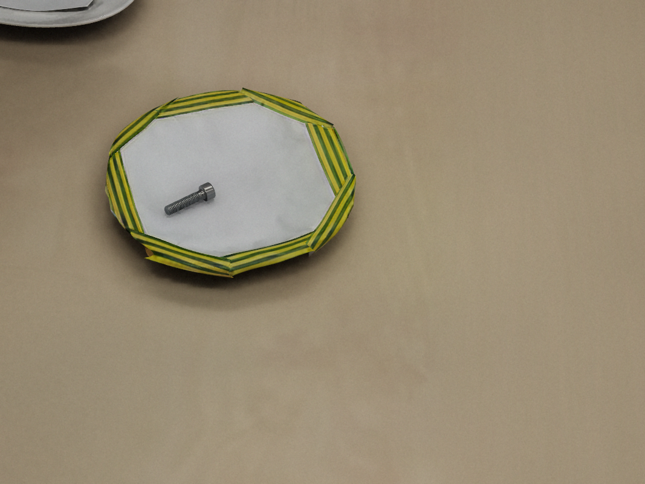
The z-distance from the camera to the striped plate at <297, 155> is 117cm.
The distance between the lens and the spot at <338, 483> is 103cm.
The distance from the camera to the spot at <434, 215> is 116cm.
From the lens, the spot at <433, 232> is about 115cm away.
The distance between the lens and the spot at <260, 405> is 106cm.
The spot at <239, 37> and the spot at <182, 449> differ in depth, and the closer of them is the spot at <182, 449>.
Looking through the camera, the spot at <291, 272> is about 113cm away.
